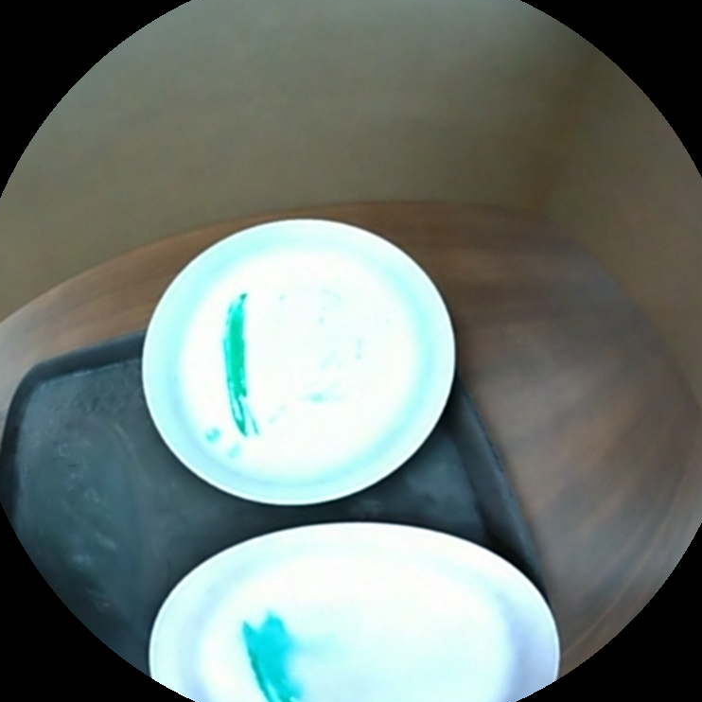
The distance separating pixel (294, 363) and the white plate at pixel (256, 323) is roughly 4 cm.
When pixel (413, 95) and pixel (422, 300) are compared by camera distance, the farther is pixel (413, 95).
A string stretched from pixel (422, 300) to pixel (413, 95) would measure 29 cm.
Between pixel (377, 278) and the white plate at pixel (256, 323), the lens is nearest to the white plate at pixel (256, 323).
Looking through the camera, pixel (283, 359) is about 15 cm away.
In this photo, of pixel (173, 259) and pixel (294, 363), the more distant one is pixel (173, 259).
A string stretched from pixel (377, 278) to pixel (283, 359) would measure 9 cm.
